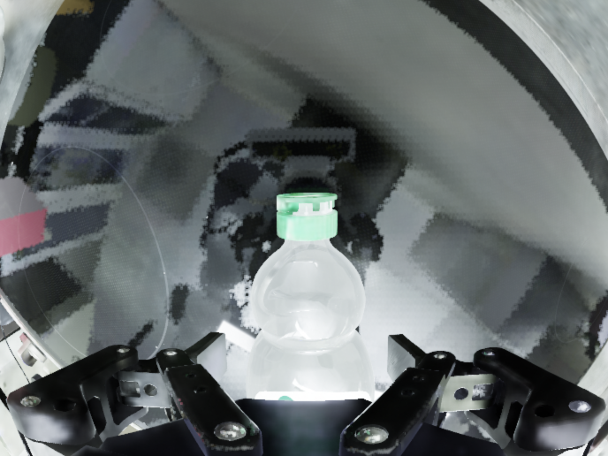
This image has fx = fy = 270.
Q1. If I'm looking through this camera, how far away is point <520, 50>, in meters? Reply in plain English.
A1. In camera coordinates, point <520, 50> has a depth of 0.133 m.

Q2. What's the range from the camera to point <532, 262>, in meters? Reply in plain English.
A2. Point <532, 262> has a depth from the camera of 0.166 m.

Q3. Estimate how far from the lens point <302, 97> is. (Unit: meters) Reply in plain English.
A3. Along the camera's viewing axis, point <302, 97> is 0.148 m out.

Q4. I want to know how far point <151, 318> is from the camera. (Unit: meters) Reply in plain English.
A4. The range from the camera to point <151, 318> is 0.180 m.

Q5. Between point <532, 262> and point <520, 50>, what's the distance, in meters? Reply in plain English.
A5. Point <532, 262> and point <520, 50> sit about 0.174 m from each other.

